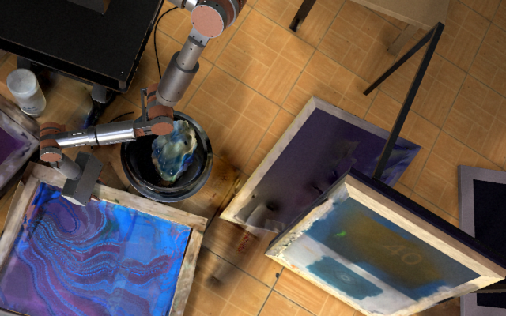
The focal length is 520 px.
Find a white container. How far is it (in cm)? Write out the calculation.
Location: (32, 102)
Endpoints: (19, 105), (44, 96)
Apparent size = √((44 - 19)² + (105 - 96)²) = 27 px
Physical size ≈ 8.4 cm
Distance = focal length · physical size / apparent size = 520 · 8.4 / 27 = 161.8 cm
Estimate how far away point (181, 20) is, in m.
2.027
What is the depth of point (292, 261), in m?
1.797
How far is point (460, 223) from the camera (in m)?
2.040
